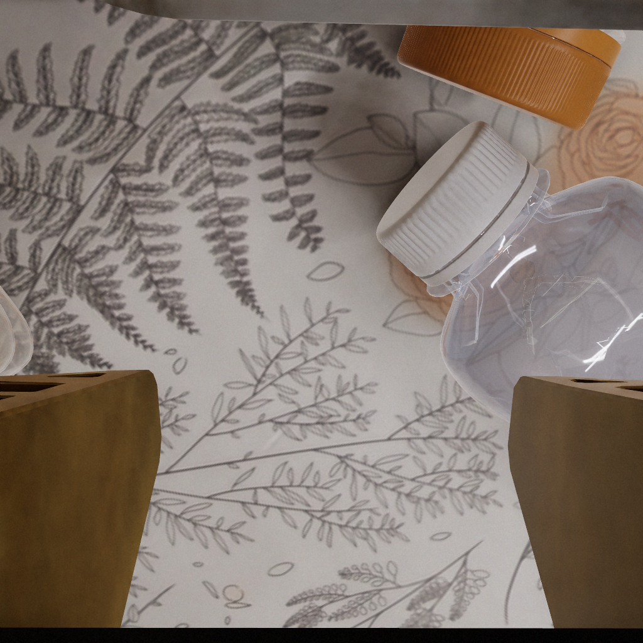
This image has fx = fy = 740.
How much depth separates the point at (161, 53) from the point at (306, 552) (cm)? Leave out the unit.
4.1

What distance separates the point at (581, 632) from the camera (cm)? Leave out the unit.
2.3

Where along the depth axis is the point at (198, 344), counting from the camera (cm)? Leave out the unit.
19.5

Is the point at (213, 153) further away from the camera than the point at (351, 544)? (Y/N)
N

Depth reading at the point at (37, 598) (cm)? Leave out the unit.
6.5

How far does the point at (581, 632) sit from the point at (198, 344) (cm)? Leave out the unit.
17.7

